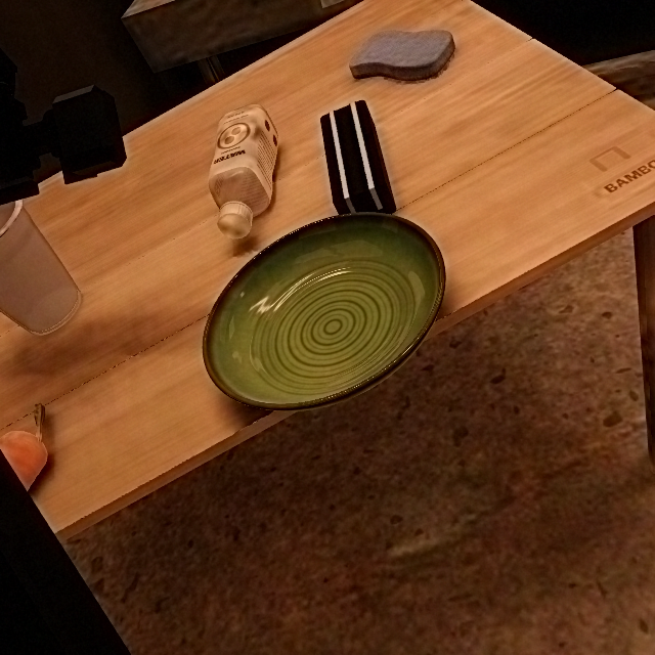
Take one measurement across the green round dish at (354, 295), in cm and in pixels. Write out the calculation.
Real size: about 20.0 cm
Endpoints: (213, 381), (437, 246)
Size in the image = sqrt((437 - 213)^2 + (381 - 246)^2) = 262 px
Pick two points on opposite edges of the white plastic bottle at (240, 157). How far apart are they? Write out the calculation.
Real size: about 6.7 cm
Endpoints: (214, 154), (275, 163)
Size in the image = sqrt((275 - 214)^2 + (163 - 154)^2) = 62 px
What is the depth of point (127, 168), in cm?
91.8
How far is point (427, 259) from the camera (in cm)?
55.0
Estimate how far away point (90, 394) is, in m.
0.65
